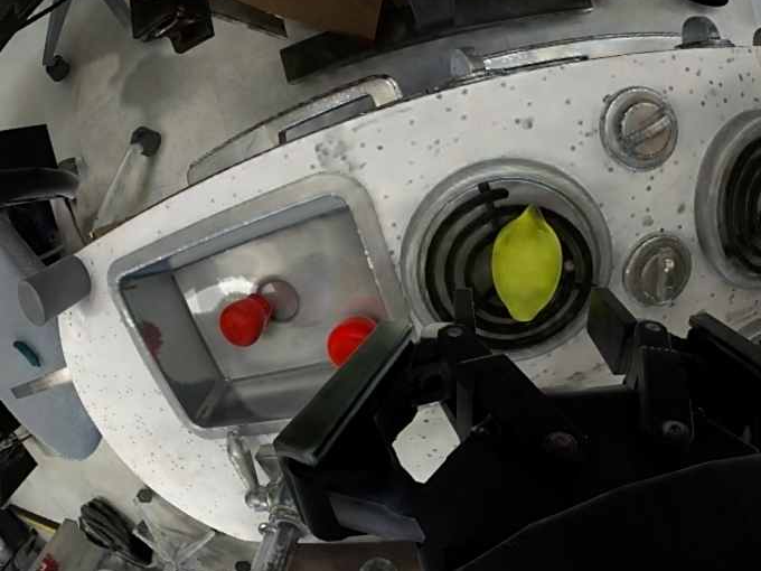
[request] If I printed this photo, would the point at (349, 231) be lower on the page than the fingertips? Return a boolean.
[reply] False.
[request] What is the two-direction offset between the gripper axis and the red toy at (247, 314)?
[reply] The alignment correction needed for the red toy at (247, 314) in the tool frame is 0.196 metres to the left and 0.067 metres down.
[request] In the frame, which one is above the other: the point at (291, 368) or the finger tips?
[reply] The finger tips appear above the point at (291, 368) in the frame.
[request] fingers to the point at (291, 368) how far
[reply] Measured at the fingertips, my distance to the point at (291, 368) is 0.277 metres.
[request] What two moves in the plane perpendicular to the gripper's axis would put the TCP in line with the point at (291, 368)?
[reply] Aligning the claw with the point at (291, 368) in the gripper's frame takes 0.184 metres to the left and 0.144 metres down.
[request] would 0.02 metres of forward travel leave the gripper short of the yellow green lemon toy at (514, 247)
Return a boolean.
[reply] true
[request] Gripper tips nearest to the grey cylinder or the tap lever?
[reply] Between the grey cylinder and the tap lever, the end effector is closest to the tap lever.
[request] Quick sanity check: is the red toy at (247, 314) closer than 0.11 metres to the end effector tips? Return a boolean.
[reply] false
